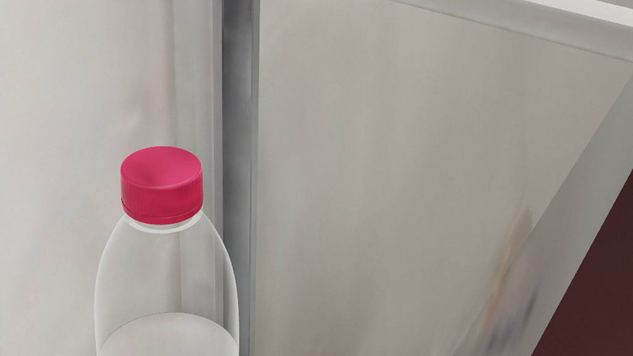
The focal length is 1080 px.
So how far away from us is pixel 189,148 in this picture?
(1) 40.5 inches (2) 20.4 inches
2

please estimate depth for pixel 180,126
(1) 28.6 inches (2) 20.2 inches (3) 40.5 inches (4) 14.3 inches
2

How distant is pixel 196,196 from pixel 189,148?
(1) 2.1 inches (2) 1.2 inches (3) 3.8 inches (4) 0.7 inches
3

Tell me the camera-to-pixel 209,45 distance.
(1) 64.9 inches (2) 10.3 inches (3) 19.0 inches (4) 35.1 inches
3

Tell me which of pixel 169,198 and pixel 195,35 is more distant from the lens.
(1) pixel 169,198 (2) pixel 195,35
2

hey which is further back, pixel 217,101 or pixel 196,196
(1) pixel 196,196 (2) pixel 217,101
2

